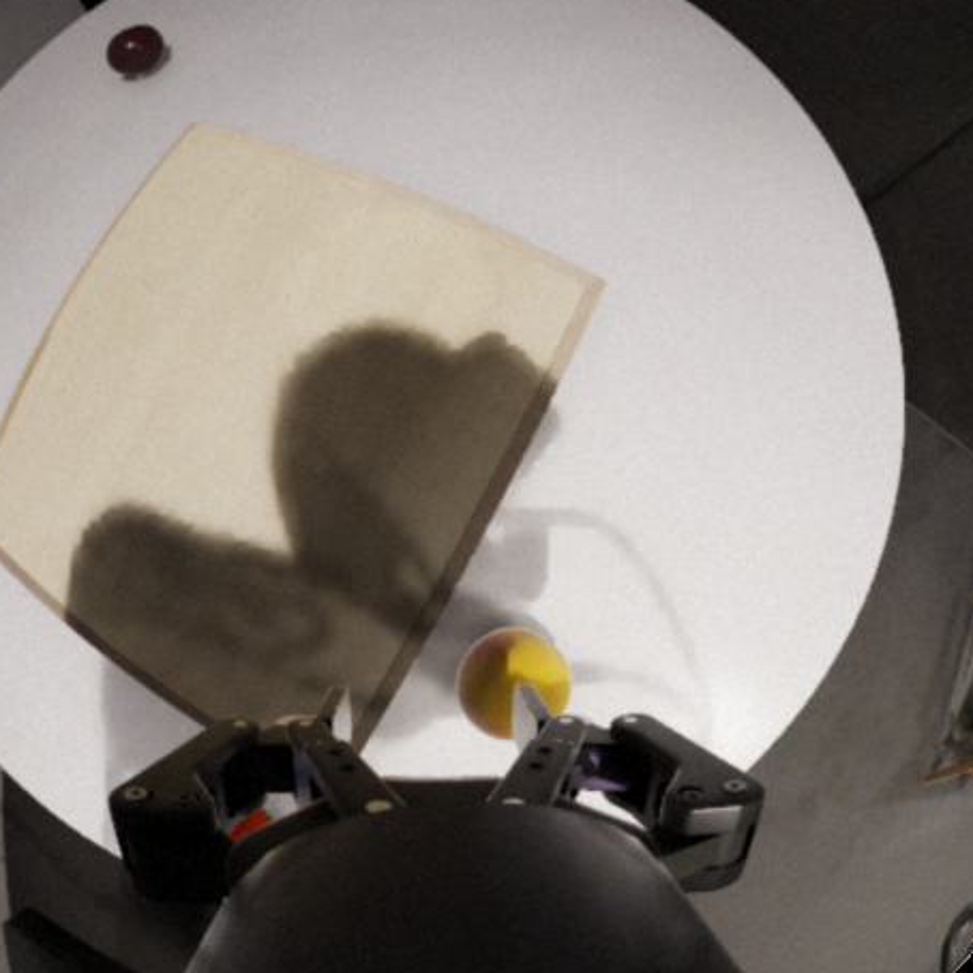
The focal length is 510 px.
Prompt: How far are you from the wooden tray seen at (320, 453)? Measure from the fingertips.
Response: Estimated at 0.123 m.

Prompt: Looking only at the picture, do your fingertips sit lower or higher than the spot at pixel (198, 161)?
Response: In the picture, the fingertips appear lower than the spot at pixel (198, 161).

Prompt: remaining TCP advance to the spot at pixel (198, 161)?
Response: Something like 0.044 m.

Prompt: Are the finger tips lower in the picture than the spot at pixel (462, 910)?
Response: No.

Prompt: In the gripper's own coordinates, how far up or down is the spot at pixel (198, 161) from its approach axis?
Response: Around 0.285 m up, I think.

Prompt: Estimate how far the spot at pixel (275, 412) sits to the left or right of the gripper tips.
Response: It's 0.074 m to the left.

